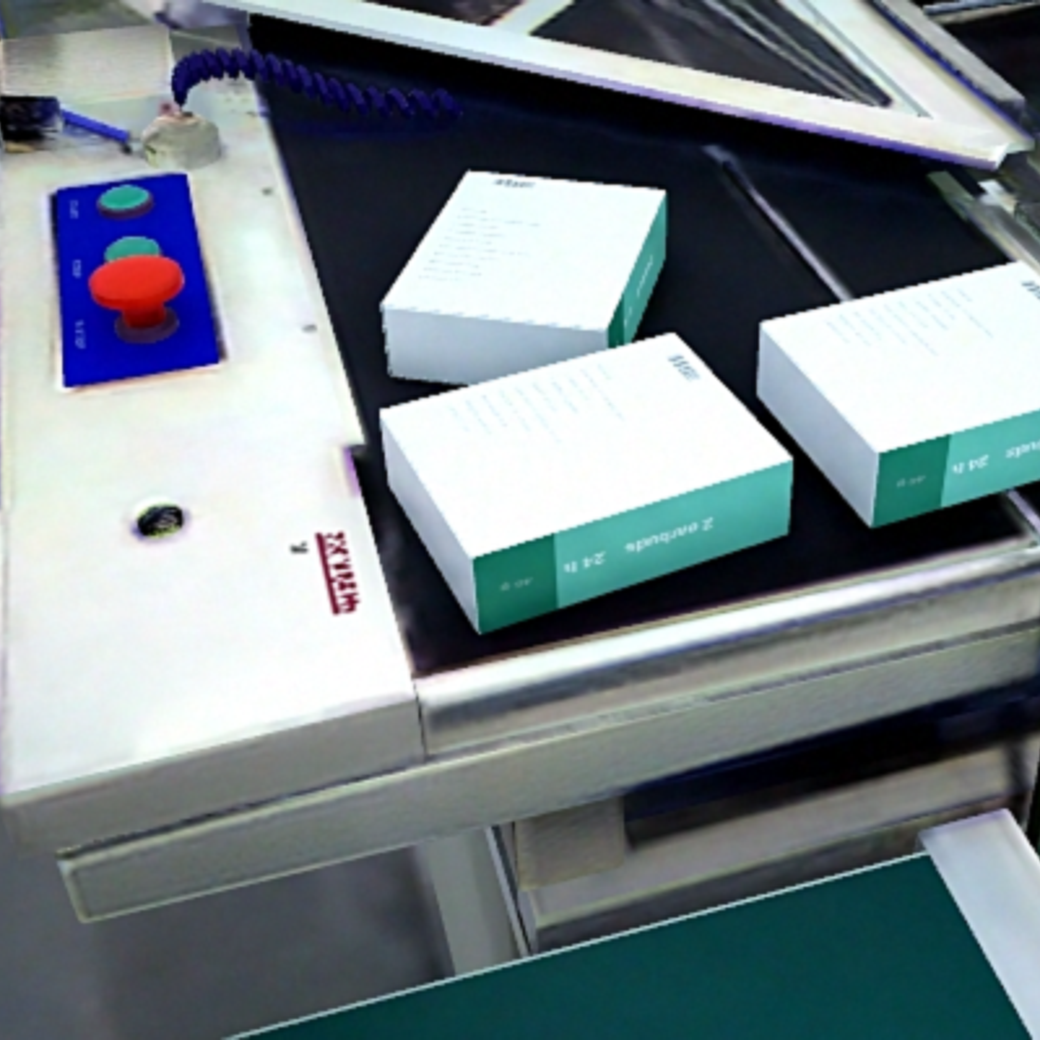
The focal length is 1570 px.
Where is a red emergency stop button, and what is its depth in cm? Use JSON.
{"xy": [144, 287], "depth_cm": 67.7}
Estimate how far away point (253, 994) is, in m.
1.408
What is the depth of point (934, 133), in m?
0.782
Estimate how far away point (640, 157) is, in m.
0.854
